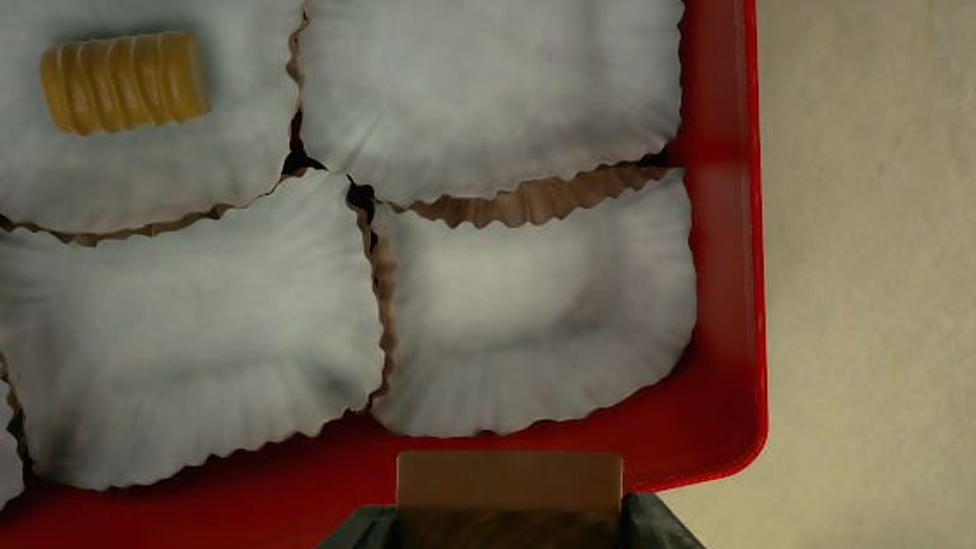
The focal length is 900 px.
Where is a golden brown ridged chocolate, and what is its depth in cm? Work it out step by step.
Position in the image: (128, 90)
Edge pixels: (119, 38), (129, 130)
Size in pixels = √((129 - 119)² + (130 - 38)²) = 93 px
Real size ≈ 2.0 cm
Depth = focal length × real size / size in pixels = 900 × 2.0 / 93 = 19.4 cm
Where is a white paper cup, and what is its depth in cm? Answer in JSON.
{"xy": [480, 344], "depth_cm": 24.3}
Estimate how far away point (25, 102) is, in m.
0.203
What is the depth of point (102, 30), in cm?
20.2
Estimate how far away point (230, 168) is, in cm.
20.8
